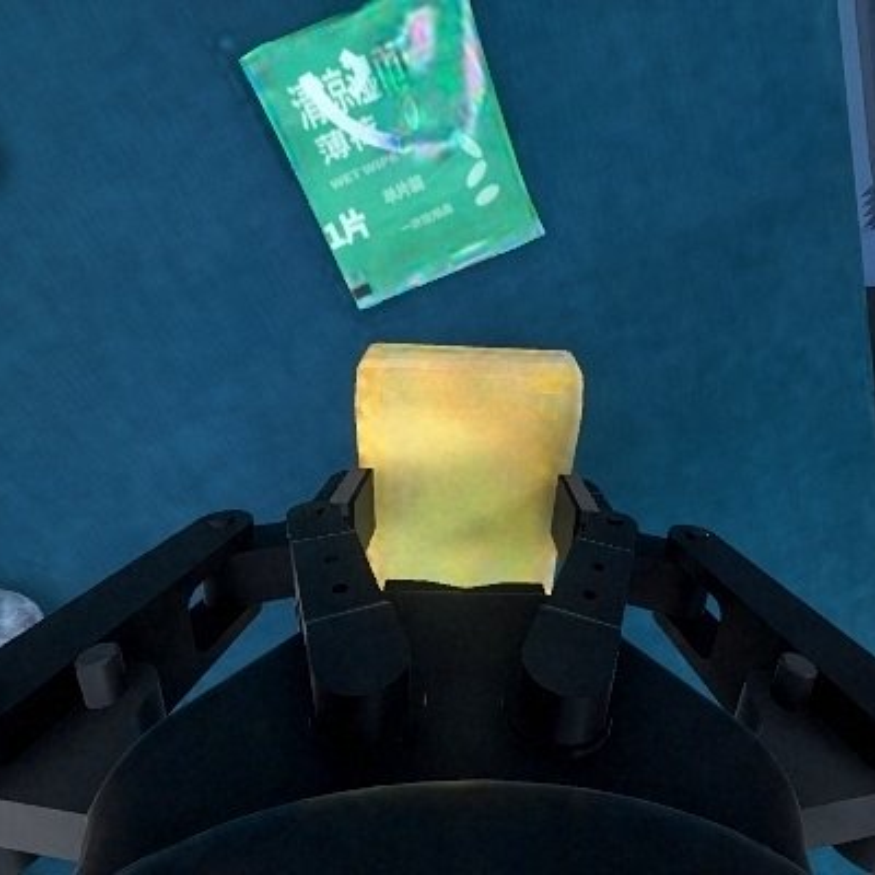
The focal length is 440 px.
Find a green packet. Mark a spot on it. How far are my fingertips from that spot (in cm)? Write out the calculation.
Where the fingertips would meet: at (465, 491), depth ≈ 15.3 cm
Green packet: at (377, 92), depth ≈ 17.3 cm
Ahead = object depth - fingertip depth = 17.3 - 15.3 = 2.0 cm
Right of the fingertips ≈ -3.6 cm
Down from the fingertips ≈ -15.3 cm
Distance = √(ahead² + right² + down²) = √(2.0² + (-3.6)² + (-15.3)²) = 15.8 cm
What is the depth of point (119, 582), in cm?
7.8
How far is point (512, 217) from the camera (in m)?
0.193
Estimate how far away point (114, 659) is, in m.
0.064
